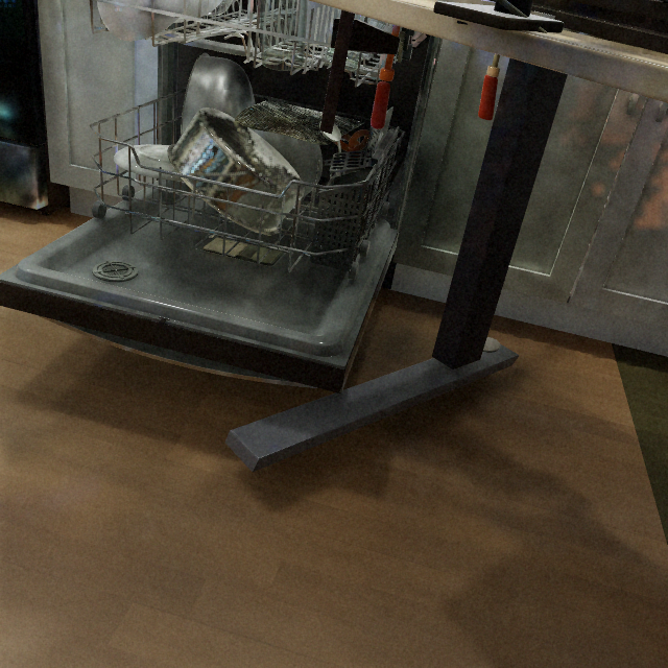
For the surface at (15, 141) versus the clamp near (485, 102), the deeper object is the surface at (15, 141).
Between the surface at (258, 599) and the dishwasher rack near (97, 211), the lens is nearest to the surface at (258, 599).
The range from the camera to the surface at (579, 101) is 1.33 m.
